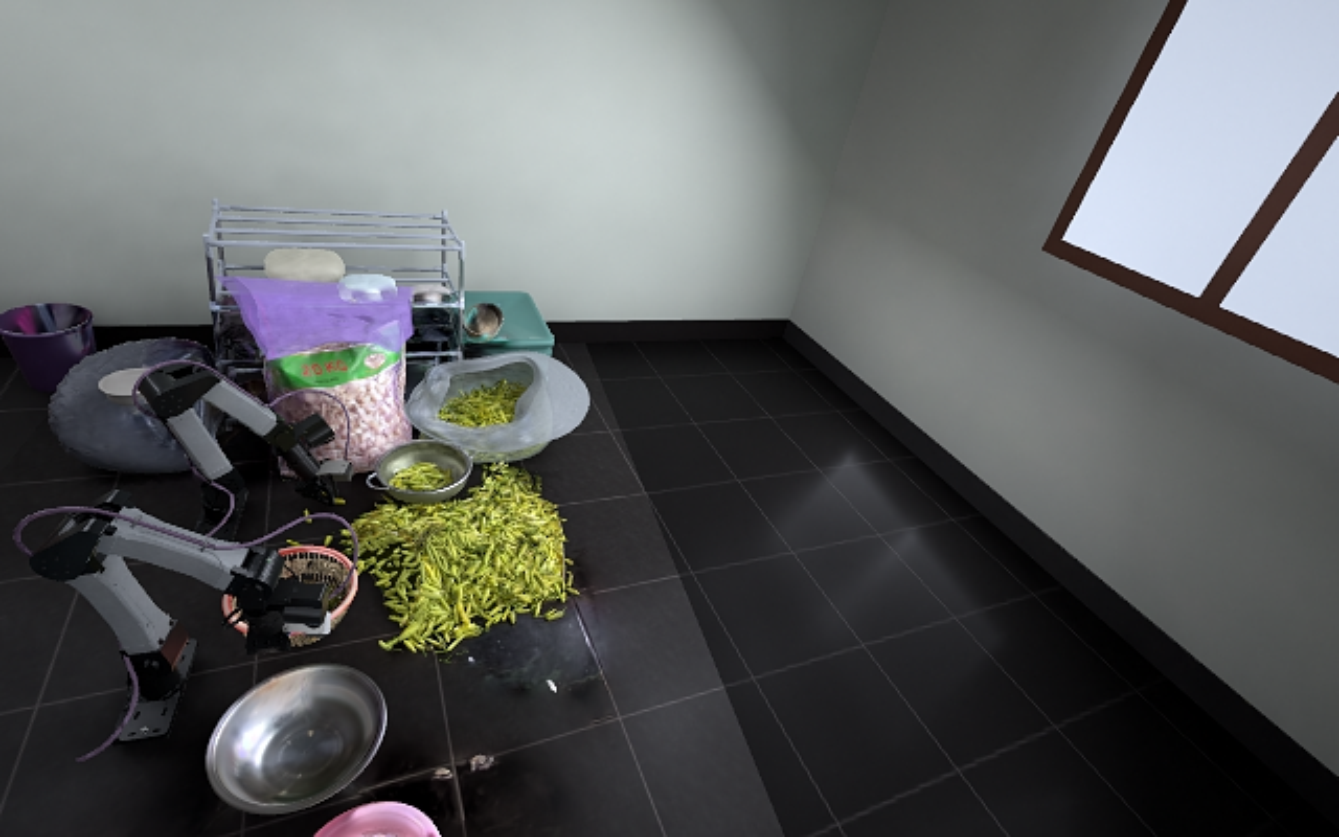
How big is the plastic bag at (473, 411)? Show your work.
Physical size: about 51.8 cm
Edges: (411, 422), (587, 394)
Size in the image = sqrt((587 - 411)^2 + (422 - 394)^2) = 178 px
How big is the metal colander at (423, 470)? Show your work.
Physical size: about 24.9 cm
Edges: (379, 456), (464, 484)
Size in the image = sqrt((464 - 379)^2 + (484 - 456)^2) = 89 px
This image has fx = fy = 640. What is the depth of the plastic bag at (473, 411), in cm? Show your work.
Depth = focal length * physical size / size in the image = 640 * 51.8 / 178 = 186.2 cm
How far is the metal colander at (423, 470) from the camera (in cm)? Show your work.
Depth = focal length * physical size / size in the image = 640 * 24.9 / 89 = 179.1 cm
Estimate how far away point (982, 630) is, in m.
1.76
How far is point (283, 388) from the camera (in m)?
1.64
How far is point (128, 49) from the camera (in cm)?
166.9
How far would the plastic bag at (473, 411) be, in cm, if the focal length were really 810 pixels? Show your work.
Depth = focal length * physical size / size in the image = 810 * 51.8 / 178 = 235.7 cm
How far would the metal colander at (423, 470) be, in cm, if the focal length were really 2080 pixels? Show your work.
Depth = focal length * physical size / size in the image = 2080 * 24.9 / 89 = 581.9 cm
